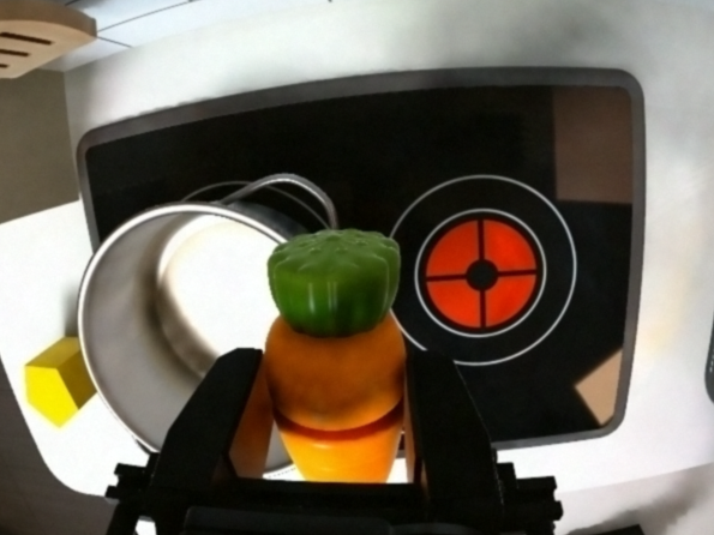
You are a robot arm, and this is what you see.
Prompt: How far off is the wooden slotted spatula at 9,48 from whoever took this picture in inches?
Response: Approx. 3.7 inches.

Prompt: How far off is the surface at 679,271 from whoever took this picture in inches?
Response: Approx. 7.9 inches.

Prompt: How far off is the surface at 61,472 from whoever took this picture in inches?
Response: Approx. 10.9 inches.

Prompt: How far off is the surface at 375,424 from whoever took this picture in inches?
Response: Approx. 4.5 inches.

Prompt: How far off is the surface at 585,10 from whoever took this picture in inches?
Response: Approx. 6.9 inches.

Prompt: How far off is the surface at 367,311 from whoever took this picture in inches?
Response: Approx. 4.1 inches.

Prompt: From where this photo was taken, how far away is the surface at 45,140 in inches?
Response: Approx. 7.5 inches.

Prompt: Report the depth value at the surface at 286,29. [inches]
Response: Approx. 7.5 inches.

